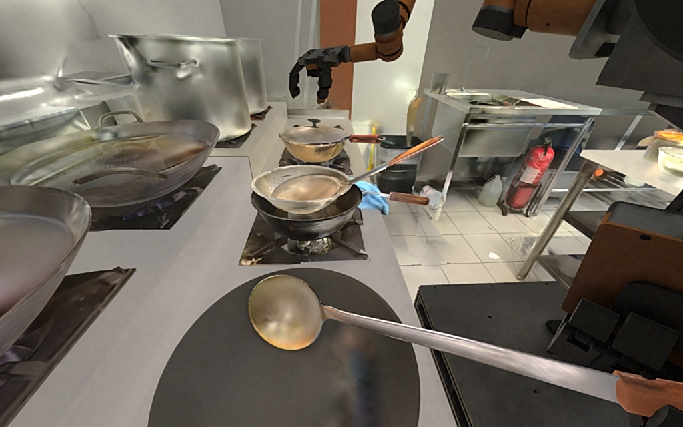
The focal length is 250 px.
<question>please estimate depth for the spot at pixel 671,6</question>
<answer>6.6cm</answer>
<question>I'd like the distance from the camera to the skimmer at 318,186.</question>
<answer>69.6cm</answer>
<question>Depth estimate for the stock pot at 155,61, please.</question>
<answer>67.2cm</answer>
<question>The spot at pixel 541,373 is how far from the camera?</question>
<answer>20.8cm</answer>
<question>Where along the depth axis is the steel ladle at 281,318, counting from the camera?</question>
<answer>39.9cm</answer>
<question>How far does the camera sit from the spot at pixel 32,202?</question>
<answer>35.8cm</answer>
